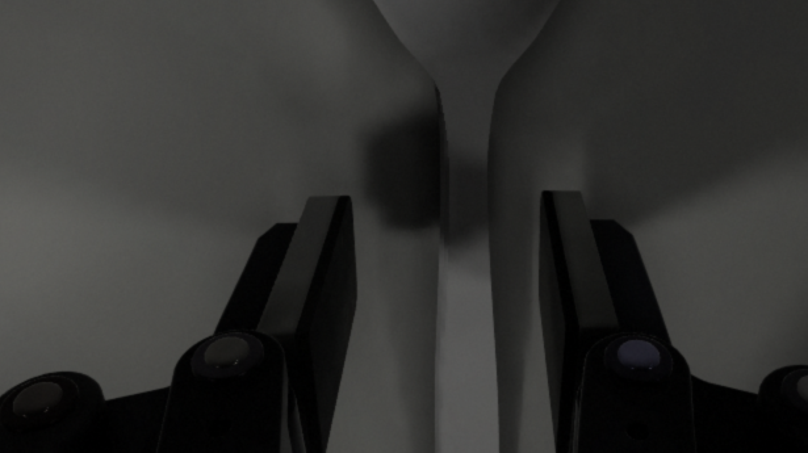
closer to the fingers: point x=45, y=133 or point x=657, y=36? point x=657, y=36
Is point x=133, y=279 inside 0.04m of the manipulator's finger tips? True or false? false
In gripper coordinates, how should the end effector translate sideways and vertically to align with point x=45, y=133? left 0.068m; up 0.015m
